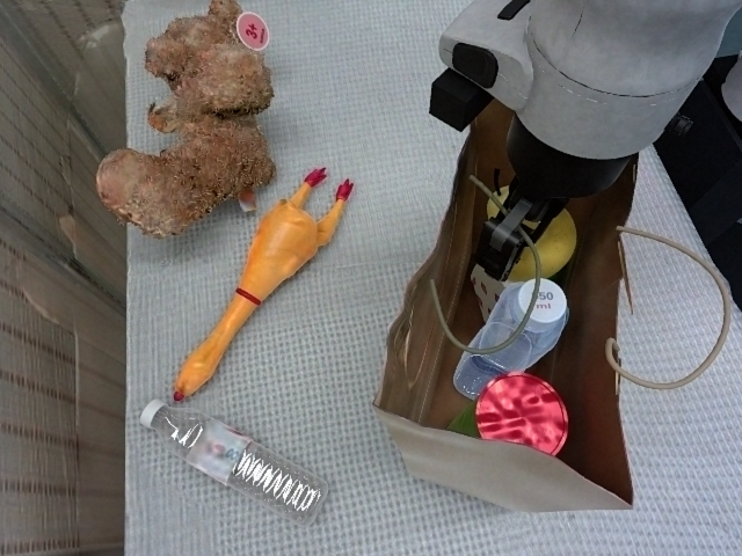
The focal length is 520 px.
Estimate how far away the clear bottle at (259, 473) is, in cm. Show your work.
Real span: about 19.6 cm
Endpoints: (154, 414), (320, 508)
Apparent span = sqrt((320 - 154)^2 + (508 - 414)^2) = 191 px
Distance = focal length * real span / apparent span = 520 * 19.6 / 191 = 53.4 cm
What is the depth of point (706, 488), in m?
0.540
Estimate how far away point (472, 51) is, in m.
0.285
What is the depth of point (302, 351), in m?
0.605
